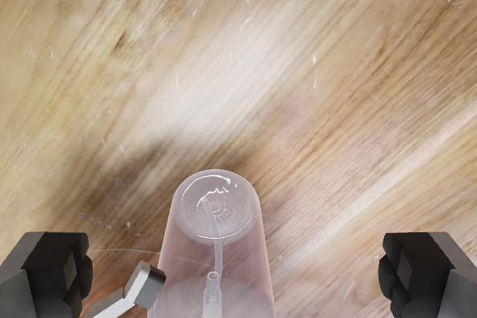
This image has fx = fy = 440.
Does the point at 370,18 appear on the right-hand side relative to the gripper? yes
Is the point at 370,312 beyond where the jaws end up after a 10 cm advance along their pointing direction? yes
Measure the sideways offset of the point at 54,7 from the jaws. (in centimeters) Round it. Should be 12 cm to the left.
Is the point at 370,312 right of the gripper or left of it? Should be right.
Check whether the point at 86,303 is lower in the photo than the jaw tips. Yes.
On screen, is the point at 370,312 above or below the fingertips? In the image, the point at 370,312 is below the fingertips.
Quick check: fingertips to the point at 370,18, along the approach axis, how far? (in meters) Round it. Something like 0.21 m.
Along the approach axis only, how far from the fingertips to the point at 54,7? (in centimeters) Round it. Around 21 cm to go.
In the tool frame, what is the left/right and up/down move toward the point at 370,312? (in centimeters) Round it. You'd move 13 cm to the right and 22 cm down.
